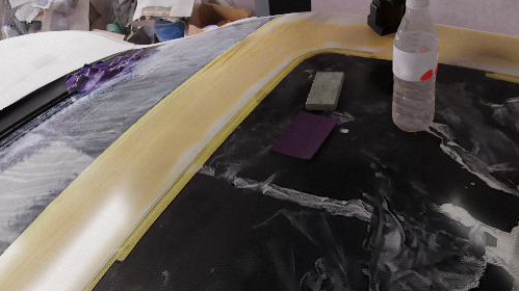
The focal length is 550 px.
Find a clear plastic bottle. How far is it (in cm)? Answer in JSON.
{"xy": [407, 77], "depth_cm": 81.1}
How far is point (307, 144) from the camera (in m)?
0.892
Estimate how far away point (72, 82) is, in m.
1.821
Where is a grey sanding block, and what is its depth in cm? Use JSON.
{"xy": [327, 85], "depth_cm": 99.3}
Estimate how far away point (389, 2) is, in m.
1.095
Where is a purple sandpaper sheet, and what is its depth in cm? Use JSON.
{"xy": [317, 128], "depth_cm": 92.0}
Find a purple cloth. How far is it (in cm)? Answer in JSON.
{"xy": [88, 81], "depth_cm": 170.8}
